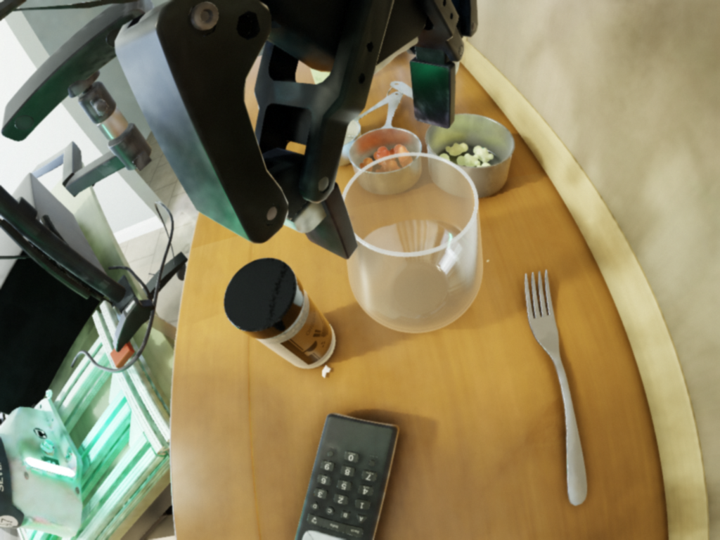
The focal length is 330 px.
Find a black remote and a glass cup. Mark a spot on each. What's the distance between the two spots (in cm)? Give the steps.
Black remote: at (344, 474), depth ≈ 17.1 cm
Glass cup: at (413, 284), depth ≈ 16.0 cm
Gap in the image plane ≈ 12.2 cm
Depth gap = 17.1 − 16.0 = 1.1 cm
Distance = √(gap in the image plane² + depth gap²) = √(12.2² + 1.1²) = 12.2 cm
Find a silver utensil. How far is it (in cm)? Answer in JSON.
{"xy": [538, 327], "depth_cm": 21.6}
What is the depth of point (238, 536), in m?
0.176
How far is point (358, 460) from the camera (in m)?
0.175
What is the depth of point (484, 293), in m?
0.241
